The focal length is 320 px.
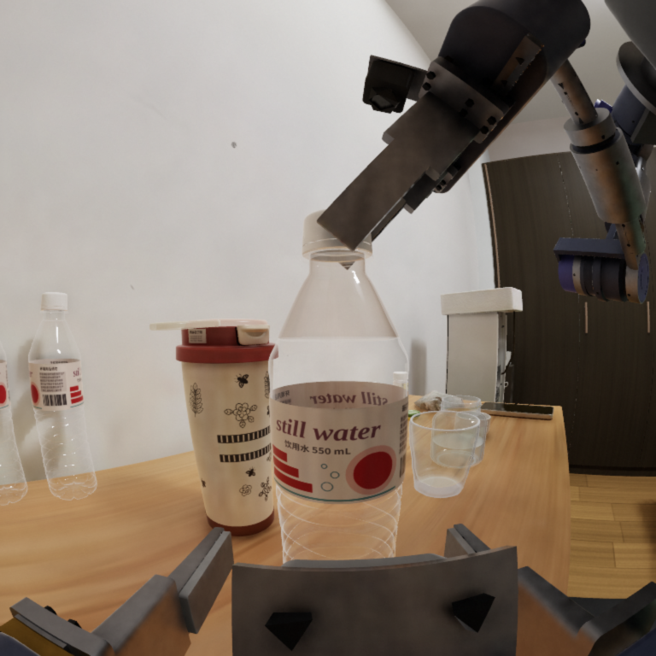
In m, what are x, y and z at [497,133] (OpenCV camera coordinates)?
(0.084, -0.096, 0.124)

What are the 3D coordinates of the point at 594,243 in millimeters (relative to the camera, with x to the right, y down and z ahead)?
(382, -121, 340)

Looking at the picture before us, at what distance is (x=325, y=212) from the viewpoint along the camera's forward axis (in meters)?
0.120

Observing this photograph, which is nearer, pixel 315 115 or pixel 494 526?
pixel 494 526

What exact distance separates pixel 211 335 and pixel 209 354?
15 mm

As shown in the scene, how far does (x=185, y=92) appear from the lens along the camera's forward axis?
40.0 centimetres

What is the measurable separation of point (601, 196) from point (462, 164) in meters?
0.245

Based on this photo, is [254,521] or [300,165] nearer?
[254,521]

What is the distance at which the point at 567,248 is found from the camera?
0.381m

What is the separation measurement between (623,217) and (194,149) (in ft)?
1.964

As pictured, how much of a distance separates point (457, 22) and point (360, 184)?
0.278 feet

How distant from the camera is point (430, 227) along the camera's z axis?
1.219m

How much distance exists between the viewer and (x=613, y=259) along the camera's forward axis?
31.7cm

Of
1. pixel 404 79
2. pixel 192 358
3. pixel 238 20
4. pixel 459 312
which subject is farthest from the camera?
pixel 459 312

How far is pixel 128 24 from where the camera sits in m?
0.285

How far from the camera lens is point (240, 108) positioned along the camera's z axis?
49.1cm

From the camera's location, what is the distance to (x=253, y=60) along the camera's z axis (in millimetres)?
501
